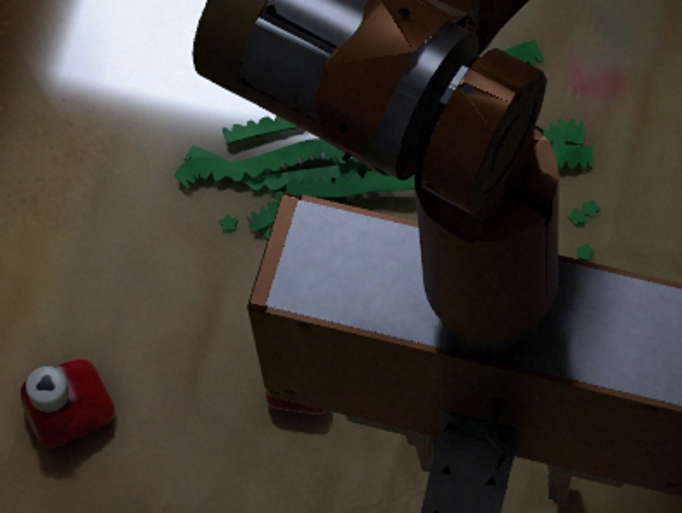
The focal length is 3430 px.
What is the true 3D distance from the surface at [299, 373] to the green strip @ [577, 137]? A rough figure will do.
The distance is about 0.2 m.
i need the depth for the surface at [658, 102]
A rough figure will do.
Maybe 1.3 m.
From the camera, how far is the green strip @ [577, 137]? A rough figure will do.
Looks like 1.3 m.
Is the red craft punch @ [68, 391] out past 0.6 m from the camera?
yes
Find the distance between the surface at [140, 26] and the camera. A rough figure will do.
1.4 m or so.
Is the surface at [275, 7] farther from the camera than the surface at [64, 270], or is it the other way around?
The surface at [64, 270] sits farther back.
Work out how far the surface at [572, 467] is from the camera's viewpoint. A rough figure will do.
I'd say 1.2 m.
